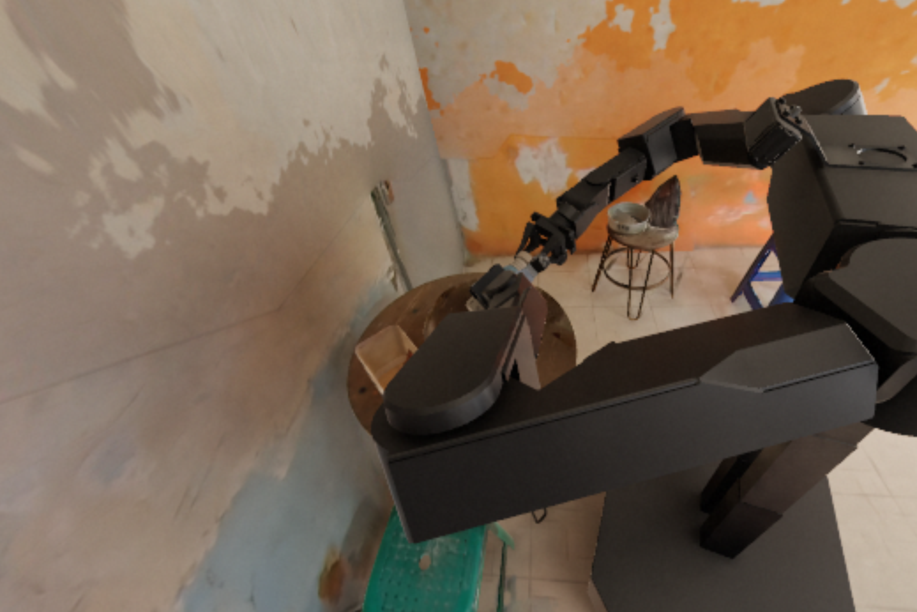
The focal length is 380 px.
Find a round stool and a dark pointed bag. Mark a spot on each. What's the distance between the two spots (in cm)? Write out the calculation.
Round stool: pixel (665, 236), depth ≈ 175.6 cm
Dark pointed bag: pixel (663, 216), depth ≈ 177.8 cm
Gap in the image plane ≈ 9.4 cm
Depth gap = 177.8 − 175.6 = 2.2 cm
Distance = √(gap in the image plane² + depth gap²) = √(9.4² + 2.2²) = 9.7 cm
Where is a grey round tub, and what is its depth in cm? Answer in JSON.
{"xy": [638, 211], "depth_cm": 186.0}
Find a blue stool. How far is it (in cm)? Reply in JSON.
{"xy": [748, 290], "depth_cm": 184.5}
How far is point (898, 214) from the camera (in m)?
0.326
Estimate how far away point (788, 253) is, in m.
0.429
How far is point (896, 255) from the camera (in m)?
0.294
